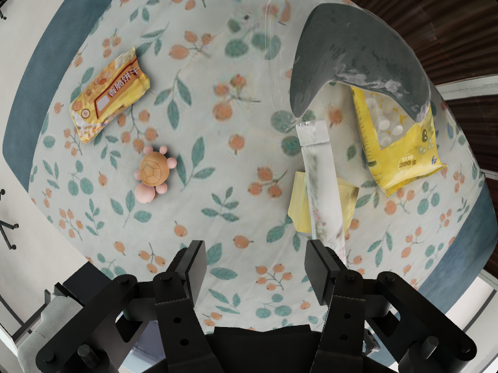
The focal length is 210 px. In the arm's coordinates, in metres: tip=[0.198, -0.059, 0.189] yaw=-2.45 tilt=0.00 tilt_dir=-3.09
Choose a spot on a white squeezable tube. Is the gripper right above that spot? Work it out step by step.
White squeezable tube: at (318, 194)
Going straight down, the gripper lands at: (251, 188)
Gap right in the image: about 0.068 m
Gap up in the image: about 0.014 m (as if seen from straight overhead; perspective puts the point's pixel below the landing spot)
Image right, in the arm's axes = (cos(yaw), sin(yaw)) = (cos(-2.45), sin(-2.45)) = (-0.770, -0.638)
Image up, in the arm's axes = (-sin(yaw), cos(yaw)) = (0.638, -0.770)
Move = gap right * image right + gap up * image up = 0.068 * (-0.770, -0.638) + 0.014 * (0.638, -0.770) = (-0.043, -0.054) m
New position = tip + move = (0.198, -0.059) + (-0.043, -0.054) = (0.155, -0.113) m
Length of the move = sqrt((-0.043)^2 + (-0.054)^2) = 0.069 m
Lined up (within 0.02 m)? 0.069 >= 0.02, so no
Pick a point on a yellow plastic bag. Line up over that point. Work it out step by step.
Yellow plastic bag: at (401, 159)
Going straight down, the gripper lands at: (251, 188)
Gap right in the image: about 0.222 m
Gap up in the image: about 0.051 m
Image right, in the arm's axes = (cos(yaw), sin(yaw)) = (cos(-2.45), sin(-2.45)) = (-0.770, -0.638)
Image up, in the arm's axes = (-sin(yaw), cos(yaw)) = (0.638, -0.770)
Move = gap right * image right + gap up * image up = 0.222 * (-0.770, -0.638) + 0.051 * (0.638, -0.770) = (-0.138, -0.181) m
New position = tip + move = (0.198, -0.059) + (-0.138, -0.181) = (0.060, -0.240) m
Length of the move = sqrt((-0.138)^2 + (-0.181)^2) = 0.228 m
Lined up to begin with (within 0.02 m)? 0.228 >= 0.02, so no
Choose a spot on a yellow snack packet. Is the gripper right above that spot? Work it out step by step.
Yellow snack packet: at (97, 96)
Going straight down, the gripper lands at: (251, 188)
Gap right in the image: about -0.244 m
Gap up in the image: about 0.152 m
Image right, in the arm's axes = (cos(yaw), sin(yaw)) = (cos(-2.45), sin(-2.45)) = (-0.770, -0.638)
Image up, in the arm's axes = (-sin(yaw), cos(yaw)) = (0.638, -0.770)
Move = gap right * image right + gap up * image up = -0.244 * (-0.770, -0.638) + 0.152 * (0.638, -0.770) = (0.285, 0.039) m
New position = tip + move = (0.198, -0.059) + (0.285, 0.039) = (0.483, -0.020) m
Length of the move = sqrt(0.285^2 + 0.039^2) = 0.288 m
Lined up (within 0.02 m)? 0.288 >= 0.02, so no
